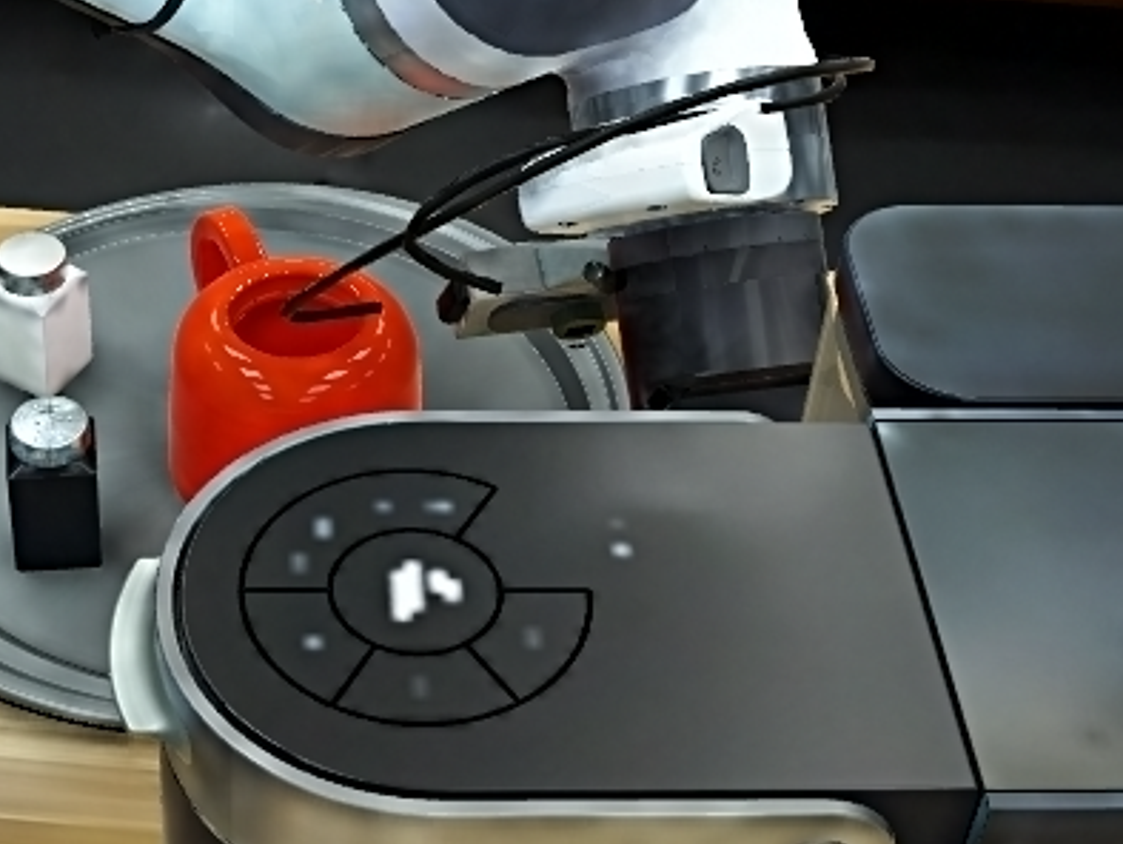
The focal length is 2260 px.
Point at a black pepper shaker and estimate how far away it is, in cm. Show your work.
Pixel: (52, 508)
Edge pixels: (47, 396), (57, 570)
Size in the image = √((57 - 47)² + (570 - 396)²) = 174 px
True size ≈ 7.3 cm
Distance from the camera = focal length × true size / size in the image = 2260 × 7.3 / 174 = 94.8 cm
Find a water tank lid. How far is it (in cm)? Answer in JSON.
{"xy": [1033, 289], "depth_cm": 57.4}
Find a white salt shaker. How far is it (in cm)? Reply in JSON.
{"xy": [32, 354], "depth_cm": 97.7}
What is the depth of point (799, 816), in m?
0.450
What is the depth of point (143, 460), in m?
0.965
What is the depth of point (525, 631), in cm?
48.3
